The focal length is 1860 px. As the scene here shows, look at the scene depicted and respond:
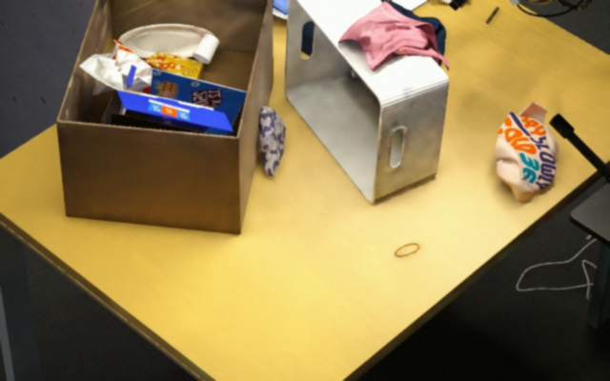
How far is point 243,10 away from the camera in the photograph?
12.837 feet

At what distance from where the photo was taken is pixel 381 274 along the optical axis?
3657 mm

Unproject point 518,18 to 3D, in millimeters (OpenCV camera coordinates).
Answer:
(482, -389, 4216)

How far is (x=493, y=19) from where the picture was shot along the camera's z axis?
13.818 feet

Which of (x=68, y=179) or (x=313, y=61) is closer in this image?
(x=68, y=179)

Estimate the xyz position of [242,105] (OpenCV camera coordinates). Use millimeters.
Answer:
(-122, -167, 3647)

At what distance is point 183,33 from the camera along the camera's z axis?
395.2 cm

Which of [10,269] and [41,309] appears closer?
[10,269]

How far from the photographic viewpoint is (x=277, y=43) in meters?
4.14

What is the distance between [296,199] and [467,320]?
0.91 meters

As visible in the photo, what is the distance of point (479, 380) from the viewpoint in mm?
4415

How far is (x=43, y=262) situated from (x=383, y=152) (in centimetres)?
128.8

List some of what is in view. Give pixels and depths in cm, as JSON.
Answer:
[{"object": "pink cloth", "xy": [392, 35], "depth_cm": 368.4}, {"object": "mottled cloth", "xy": [271, 132], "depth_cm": 382.0}]

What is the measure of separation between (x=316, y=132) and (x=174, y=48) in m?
0.35

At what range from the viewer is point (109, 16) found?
3.95 metres

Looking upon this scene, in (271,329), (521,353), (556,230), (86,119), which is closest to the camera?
(271,329)

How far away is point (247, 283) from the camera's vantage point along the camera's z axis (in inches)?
143.12

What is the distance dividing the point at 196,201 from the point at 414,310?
1.572 feet
